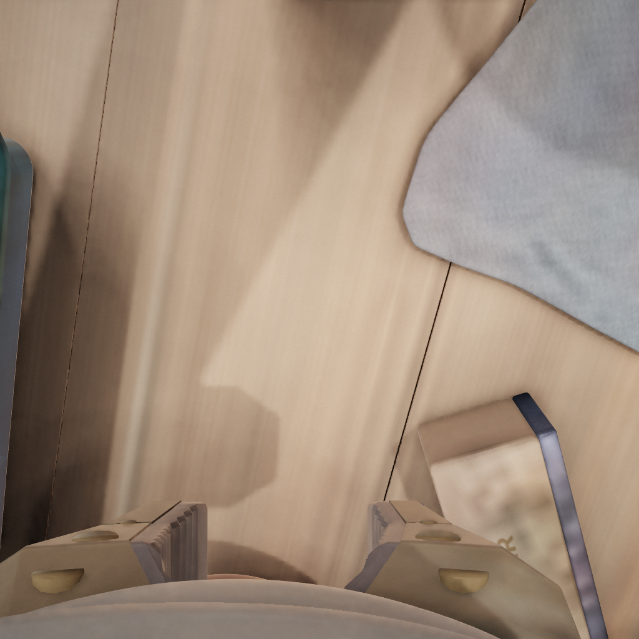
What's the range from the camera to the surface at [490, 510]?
11.1 inches
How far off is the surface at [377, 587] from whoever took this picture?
3.8 inches
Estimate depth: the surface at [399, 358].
12.0 inches
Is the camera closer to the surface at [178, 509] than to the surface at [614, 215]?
yes
